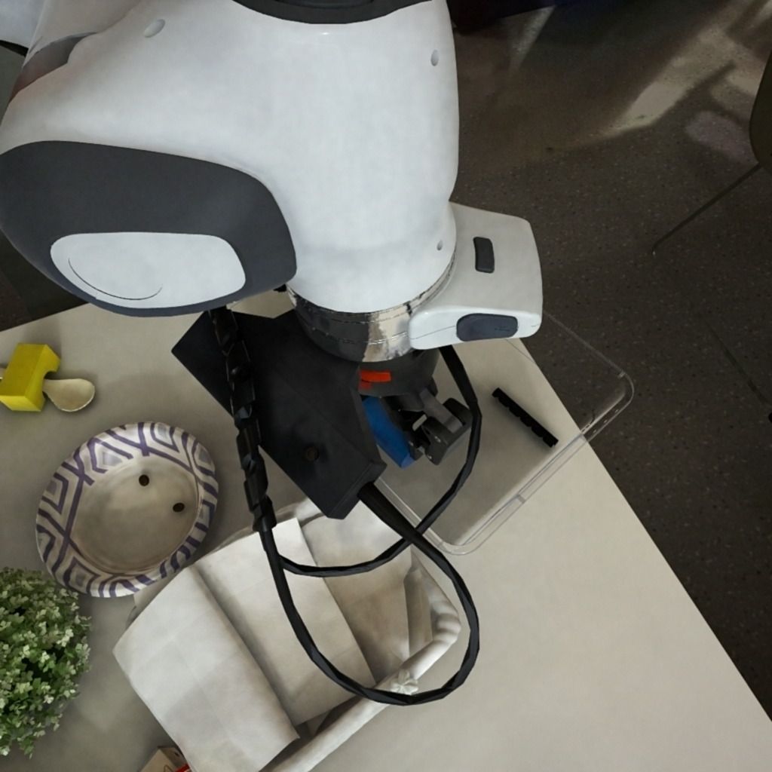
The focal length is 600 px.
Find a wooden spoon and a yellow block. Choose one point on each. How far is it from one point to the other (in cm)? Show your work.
Wooden spoon: at (69, 396), depth: about 59.5 cm
Yellow block: at (16, 393), depth: about 56.7 cm
Offset in the image plane: about 3.6 cm
Depth offset = 59.5 - 56.7 = 2.8 cm
Distance = sqrt(offset in the image plane^2 + depth offset^2) = sqrt(3.6^2 + 2.8^2) = 4.6 cm
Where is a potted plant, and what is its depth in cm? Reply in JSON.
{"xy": [28, 669], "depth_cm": 38.8}
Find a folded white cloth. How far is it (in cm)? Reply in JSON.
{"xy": [203, 696], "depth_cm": 37.0}
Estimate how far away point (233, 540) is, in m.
0.422
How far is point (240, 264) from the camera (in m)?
0.221
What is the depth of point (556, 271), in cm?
159.6
